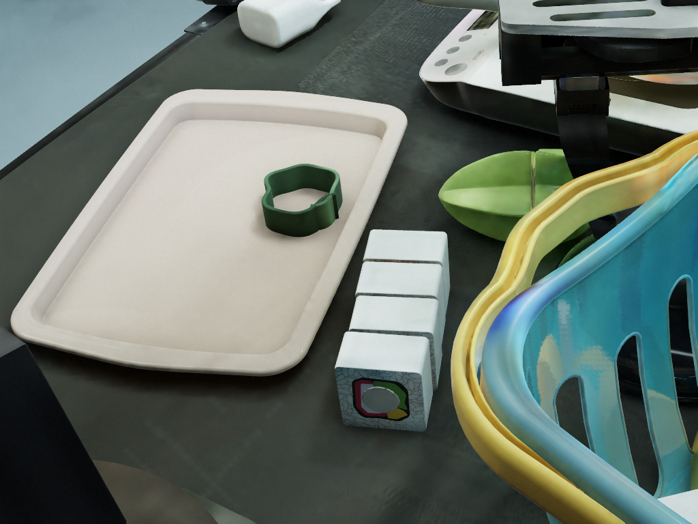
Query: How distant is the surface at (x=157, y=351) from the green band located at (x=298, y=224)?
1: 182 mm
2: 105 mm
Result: 2
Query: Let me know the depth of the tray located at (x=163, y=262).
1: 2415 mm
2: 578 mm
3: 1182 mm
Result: 2
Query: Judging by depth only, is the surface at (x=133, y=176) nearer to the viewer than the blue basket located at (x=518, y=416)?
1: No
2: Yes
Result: 1
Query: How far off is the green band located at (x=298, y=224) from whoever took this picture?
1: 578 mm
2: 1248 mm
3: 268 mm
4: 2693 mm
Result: 1
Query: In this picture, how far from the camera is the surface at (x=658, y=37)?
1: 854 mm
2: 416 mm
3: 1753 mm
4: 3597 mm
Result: 2
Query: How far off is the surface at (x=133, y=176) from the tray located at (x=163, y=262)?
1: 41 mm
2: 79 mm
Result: 2
